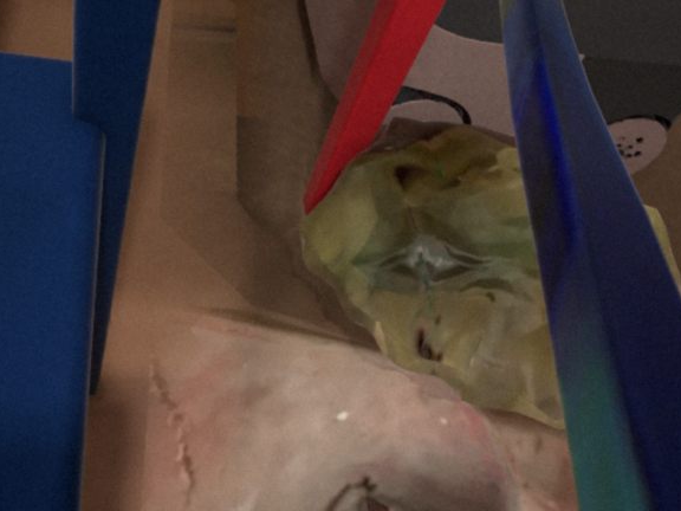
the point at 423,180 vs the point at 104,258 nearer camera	the point at 104,258
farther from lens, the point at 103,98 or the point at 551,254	the point at 103,98
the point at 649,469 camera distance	149 millimetres
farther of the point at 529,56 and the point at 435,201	the point at 435,201
